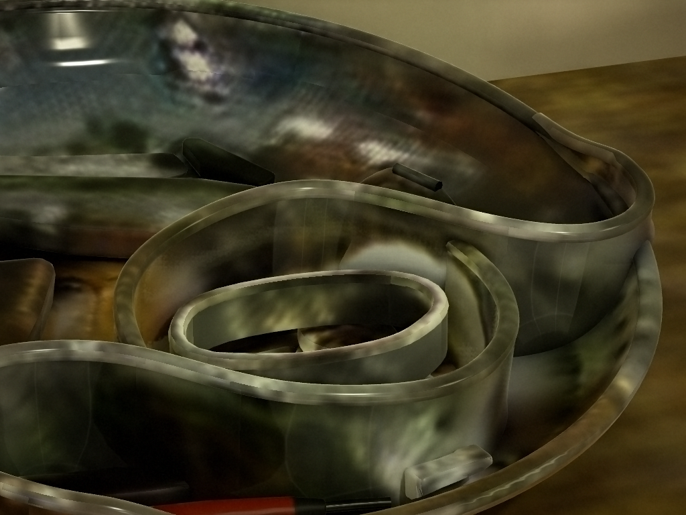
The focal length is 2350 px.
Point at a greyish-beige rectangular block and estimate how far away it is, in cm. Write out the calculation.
Pixel: (459, 462)
Edges: (405, 485), (489, 454)
Apparent span = sqrt((489 - 405)**2 + (485 - 454)**2) = 90 px
Physical span ~ 2.2 cm
Distance from the camera = focal length * physical span / apparent span = 2350 * 2.2 / 90 = 57.4 cm
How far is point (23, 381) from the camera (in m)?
0.560
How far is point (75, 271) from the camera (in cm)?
68.3
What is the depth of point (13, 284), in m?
0.643
